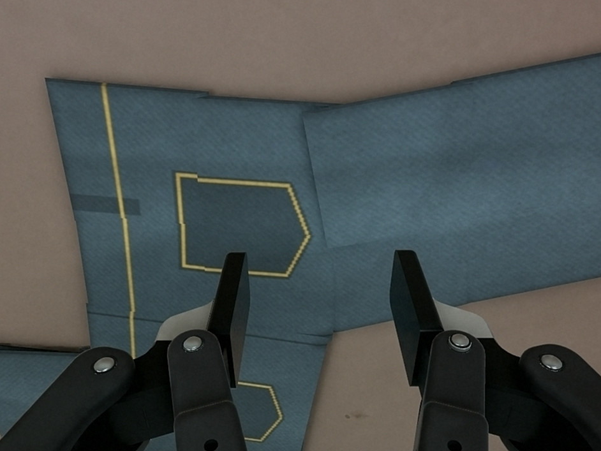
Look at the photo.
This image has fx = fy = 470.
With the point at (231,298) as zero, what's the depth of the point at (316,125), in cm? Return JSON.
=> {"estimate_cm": 10.7}
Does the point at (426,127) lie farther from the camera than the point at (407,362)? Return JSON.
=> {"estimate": true}
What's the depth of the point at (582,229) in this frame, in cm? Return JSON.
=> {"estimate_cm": 25.8}
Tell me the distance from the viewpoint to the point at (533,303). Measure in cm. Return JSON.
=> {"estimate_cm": 29.2}
